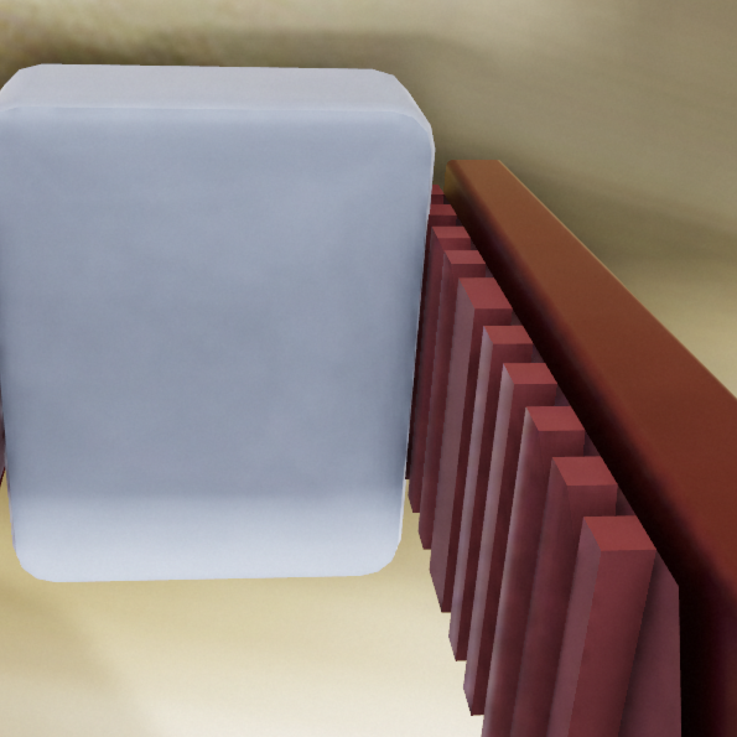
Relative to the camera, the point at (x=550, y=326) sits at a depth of 5 cm.
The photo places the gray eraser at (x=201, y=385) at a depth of 7 cm.
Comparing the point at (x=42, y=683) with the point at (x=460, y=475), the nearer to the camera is the point at (x=460, y=475).
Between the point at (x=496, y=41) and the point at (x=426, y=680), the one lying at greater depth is the point at (x=426, y=680).
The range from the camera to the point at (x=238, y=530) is 8 cm.
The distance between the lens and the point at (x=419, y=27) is 9 cm.
